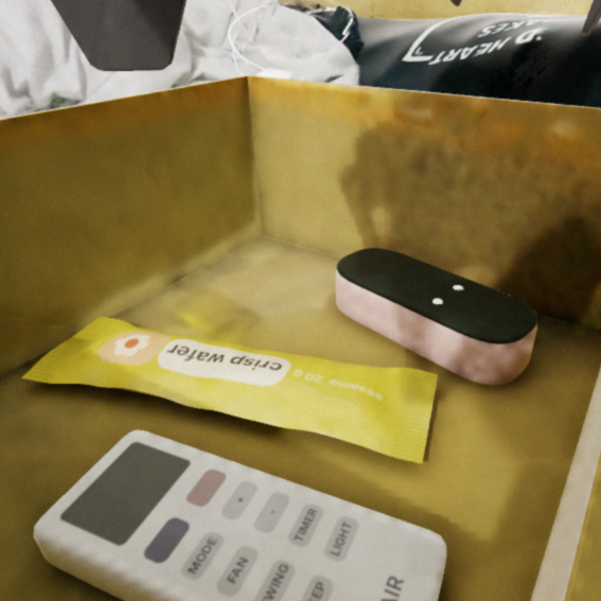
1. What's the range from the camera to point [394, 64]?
91.9 cm
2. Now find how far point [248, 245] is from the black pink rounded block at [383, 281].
13.7 cm
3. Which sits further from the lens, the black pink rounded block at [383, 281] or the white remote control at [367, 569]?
the black pink rounded block
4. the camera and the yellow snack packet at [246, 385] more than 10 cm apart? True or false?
true
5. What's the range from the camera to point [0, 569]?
16.7 cm
